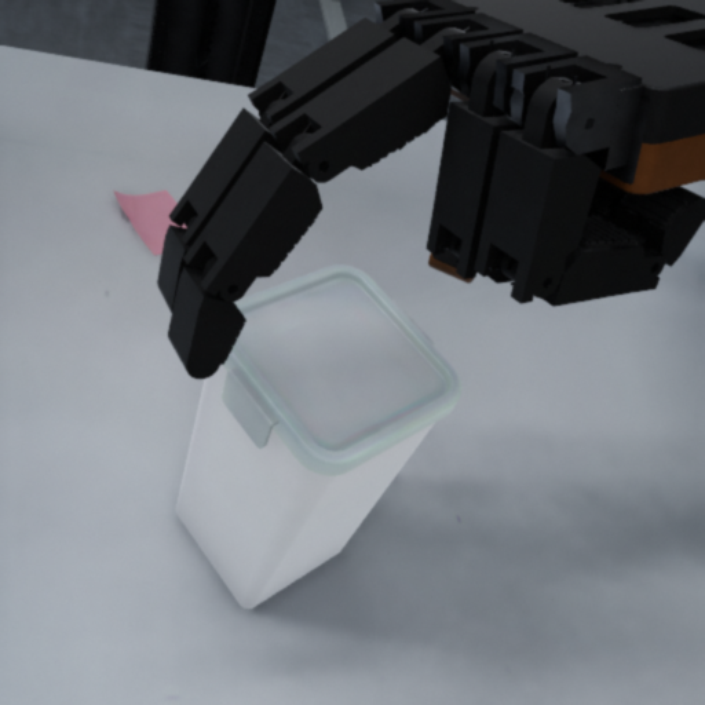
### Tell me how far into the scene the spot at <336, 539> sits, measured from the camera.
503 millimeters

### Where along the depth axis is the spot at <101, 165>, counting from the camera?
709 millimeters

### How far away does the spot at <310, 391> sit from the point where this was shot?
393 millimeters

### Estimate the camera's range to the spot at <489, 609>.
554 millimeters

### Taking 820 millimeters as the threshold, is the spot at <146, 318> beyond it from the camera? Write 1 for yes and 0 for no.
0

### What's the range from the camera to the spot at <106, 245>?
654 millimeters

